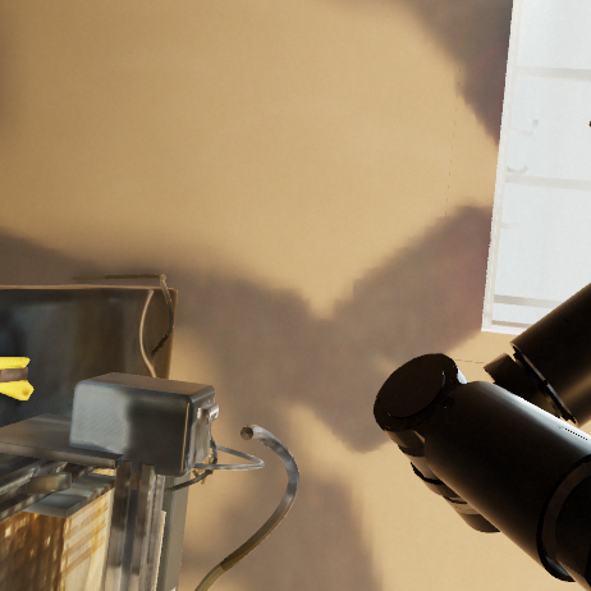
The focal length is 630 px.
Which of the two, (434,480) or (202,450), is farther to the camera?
(434,480)

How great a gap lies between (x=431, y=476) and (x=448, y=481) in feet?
0.29

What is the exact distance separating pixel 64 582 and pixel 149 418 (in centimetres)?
24.6

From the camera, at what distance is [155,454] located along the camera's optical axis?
1.112 feet

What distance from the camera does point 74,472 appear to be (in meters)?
0.38

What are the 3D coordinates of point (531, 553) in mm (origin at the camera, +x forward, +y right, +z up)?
(320, 120, -131)

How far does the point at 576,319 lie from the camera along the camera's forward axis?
1.491ft

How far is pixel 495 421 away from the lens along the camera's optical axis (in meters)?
0.36

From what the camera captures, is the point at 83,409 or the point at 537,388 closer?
the point at 83,409

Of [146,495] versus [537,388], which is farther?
[537,388]

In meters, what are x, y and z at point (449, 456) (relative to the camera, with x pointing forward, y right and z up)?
(0.377, 0.093, -0.096)

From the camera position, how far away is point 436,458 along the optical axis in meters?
0.39

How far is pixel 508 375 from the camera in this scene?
0.46 meters

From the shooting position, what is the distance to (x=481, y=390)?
39.3 centimetres

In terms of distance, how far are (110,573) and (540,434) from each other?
23.8cm

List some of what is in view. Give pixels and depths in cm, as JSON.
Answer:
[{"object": "thick curved cord", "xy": [276, 445], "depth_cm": 37.6}]

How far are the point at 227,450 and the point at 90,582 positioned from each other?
25.2 centimetres

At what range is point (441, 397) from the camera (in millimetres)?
445
